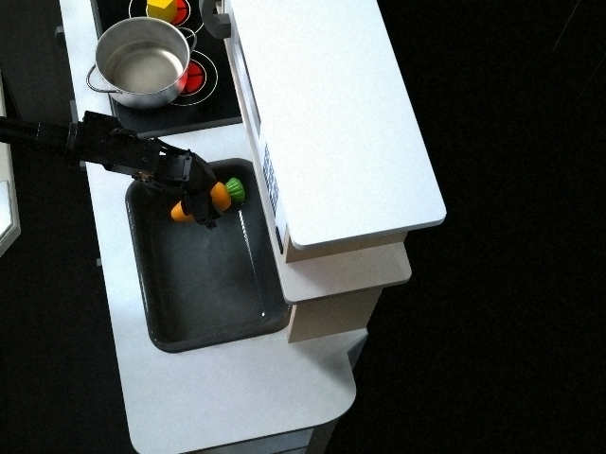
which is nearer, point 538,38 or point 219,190 point 219,190
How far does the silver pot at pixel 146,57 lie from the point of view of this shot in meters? around 1.27 m
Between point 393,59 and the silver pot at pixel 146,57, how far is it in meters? around 0.55 m
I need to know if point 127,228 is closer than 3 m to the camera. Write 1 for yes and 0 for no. 1
